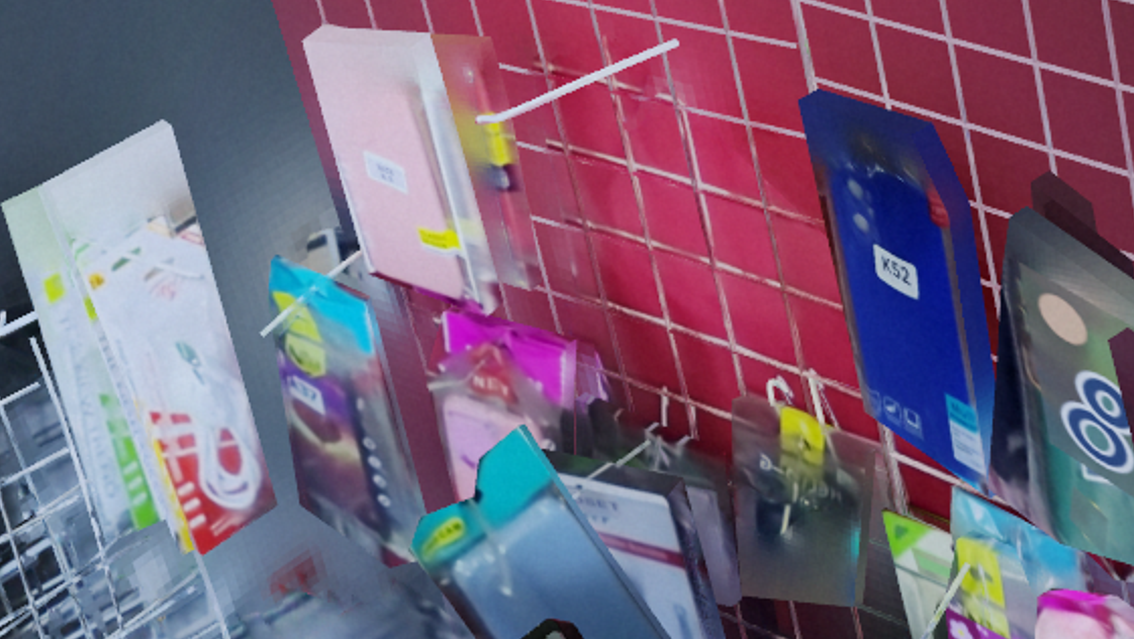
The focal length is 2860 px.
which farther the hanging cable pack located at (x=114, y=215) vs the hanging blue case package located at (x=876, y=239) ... the hanging cable pack
